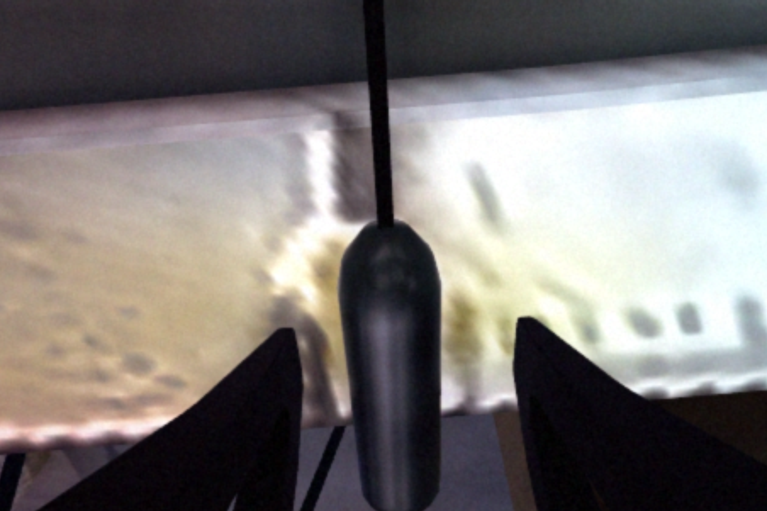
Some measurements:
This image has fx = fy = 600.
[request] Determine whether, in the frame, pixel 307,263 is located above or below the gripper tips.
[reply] Above
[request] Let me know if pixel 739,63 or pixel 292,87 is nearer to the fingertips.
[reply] Pixel 292,87
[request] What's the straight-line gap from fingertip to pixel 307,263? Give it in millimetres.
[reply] 25 millimeters
